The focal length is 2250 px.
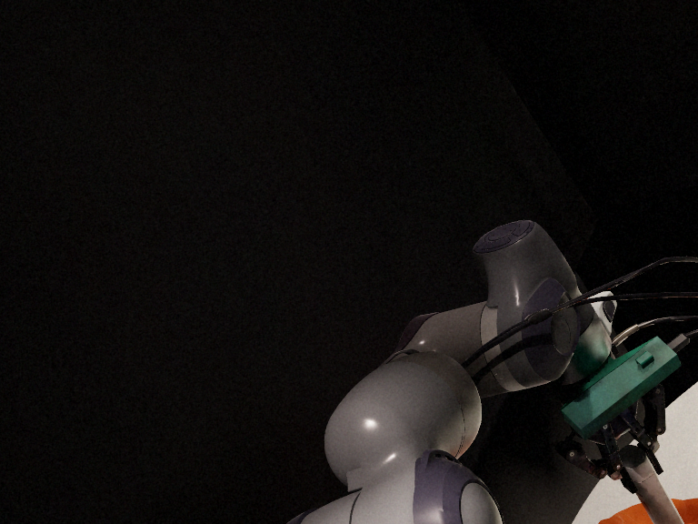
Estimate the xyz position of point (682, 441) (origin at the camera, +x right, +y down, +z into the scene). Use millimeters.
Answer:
(429, 231, 2893)

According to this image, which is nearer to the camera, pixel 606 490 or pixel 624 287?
pixel 606 490

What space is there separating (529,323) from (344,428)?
28.9 cm

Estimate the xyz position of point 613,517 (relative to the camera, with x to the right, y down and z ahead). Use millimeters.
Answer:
(304, 294, 2594)

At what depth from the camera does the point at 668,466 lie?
2867mm

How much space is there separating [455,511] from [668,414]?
1.112m

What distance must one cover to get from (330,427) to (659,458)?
98.9 cm

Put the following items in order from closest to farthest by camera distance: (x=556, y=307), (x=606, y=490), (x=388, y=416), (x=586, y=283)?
(x=388, y=416)
(x=556, y=307)
(x=606, y=490)
(x=586, y=283)

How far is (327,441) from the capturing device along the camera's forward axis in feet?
6.570

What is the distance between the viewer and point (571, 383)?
237.4cm

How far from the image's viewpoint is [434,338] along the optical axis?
90.42 inches

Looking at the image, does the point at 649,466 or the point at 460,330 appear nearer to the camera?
the point at 460,330

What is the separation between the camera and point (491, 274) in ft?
7.545

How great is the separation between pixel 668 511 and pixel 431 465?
2.067 ft

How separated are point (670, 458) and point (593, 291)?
766mm

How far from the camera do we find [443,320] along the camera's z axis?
2308 mm

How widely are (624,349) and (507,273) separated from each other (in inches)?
67.44

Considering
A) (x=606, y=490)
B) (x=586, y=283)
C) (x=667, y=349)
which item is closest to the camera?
(x=667, y=349)

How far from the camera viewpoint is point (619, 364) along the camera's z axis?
7.719 ft

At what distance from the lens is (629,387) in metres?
2.329

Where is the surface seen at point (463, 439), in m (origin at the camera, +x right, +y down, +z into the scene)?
(0.105, 0.162, 2.056)

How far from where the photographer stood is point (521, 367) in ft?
7.397

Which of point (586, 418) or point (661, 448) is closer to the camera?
point (586, 418)
